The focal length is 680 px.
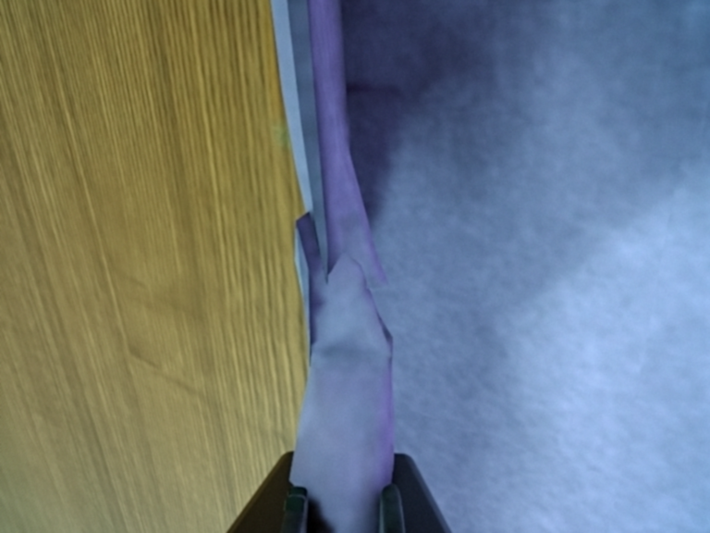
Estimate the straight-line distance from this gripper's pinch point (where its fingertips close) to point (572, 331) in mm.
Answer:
63

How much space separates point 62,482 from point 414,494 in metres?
0.348

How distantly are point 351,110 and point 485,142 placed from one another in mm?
31

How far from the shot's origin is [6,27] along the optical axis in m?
0.229

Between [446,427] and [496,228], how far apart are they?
0.057 metres

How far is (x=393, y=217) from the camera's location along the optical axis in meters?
0.151

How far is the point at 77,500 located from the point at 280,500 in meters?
0.338

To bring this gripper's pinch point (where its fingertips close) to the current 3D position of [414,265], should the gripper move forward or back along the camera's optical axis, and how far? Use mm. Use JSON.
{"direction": "forward", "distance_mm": 56}

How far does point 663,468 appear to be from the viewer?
0.136 meters

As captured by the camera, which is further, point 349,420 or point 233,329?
point 233,329

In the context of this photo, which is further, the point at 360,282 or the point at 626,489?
the point at 626,489

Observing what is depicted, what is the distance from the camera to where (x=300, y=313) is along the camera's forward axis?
7.61 inches

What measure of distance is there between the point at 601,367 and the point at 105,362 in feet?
0.693

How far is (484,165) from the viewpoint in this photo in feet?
0.436

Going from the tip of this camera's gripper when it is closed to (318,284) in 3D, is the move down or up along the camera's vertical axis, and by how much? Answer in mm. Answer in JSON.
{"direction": "up", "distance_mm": 29}

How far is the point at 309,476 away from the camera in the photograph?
0.078 m

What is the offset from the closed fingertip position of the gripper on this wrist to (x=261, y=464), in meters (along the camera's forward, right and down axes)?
(0.142, -0.032, 0.038)

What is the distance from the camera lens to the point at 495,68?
12.5 cm

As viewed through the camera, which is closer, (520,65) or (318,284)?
(318,284)

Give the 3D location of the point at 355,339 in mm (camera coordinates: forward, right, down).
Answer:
(86, 0, 9)

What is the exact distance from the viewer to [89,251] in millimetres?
254

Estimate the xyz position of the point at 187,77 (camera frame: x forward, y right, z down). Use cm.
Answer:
(18.4, -4.5, -5.1)

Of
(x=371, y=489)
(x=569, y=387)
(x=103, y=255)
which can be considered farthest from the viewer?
(x=103, y=255)

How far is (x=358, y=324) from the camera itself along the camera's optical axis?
86mm

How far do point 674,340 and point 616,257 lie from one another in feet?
0.060

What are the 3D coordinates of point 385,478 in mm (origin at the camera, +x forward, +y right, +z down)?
(81, 4, 25)

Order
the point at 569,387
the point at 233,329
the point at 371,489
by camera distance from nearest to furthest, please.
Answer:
the point at 371,489, the point at 569,387, the point at 233,329
